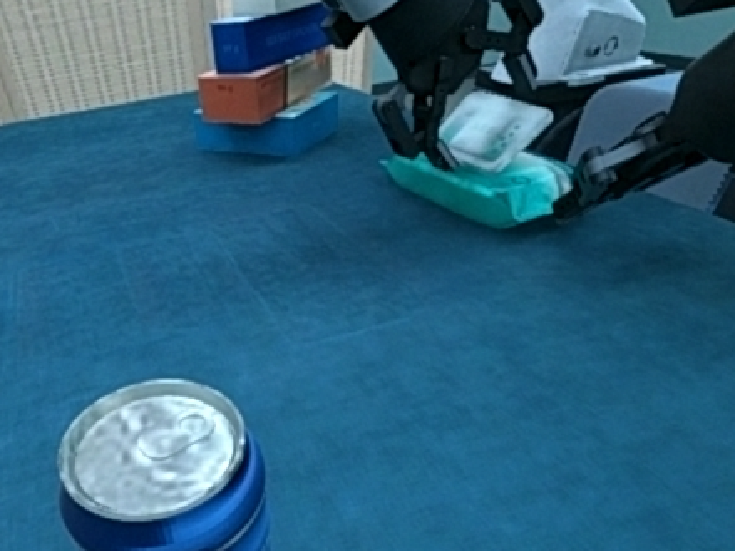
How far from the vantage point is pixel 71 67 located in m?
1.302

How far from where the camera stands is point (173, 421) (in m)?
0.134

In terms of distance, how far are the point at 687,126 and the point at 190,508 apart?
1.337ft

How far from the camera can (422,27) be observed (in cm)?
48.8

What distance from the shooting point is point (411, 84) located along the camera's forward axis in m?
0.524

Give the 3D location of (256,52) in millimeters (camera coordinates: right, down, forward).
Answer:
(-171, -254, 712)

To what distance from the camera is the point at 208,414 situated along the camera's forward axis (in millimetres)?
138

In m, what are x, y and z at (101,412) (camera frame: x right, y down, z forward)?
(-0.086, 0.042, 0.134)

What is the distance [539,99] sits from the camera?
97.8 cm

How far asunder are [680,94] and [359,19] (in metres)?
0.227

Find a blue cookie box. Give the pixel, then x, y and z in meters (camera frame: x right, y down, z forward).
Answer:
(312, 123), at (-0.114, -0.187, 0.791)

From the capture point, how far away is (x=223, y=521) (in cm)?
11.4

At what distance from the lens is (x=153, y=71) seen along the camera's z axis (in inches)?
55.91
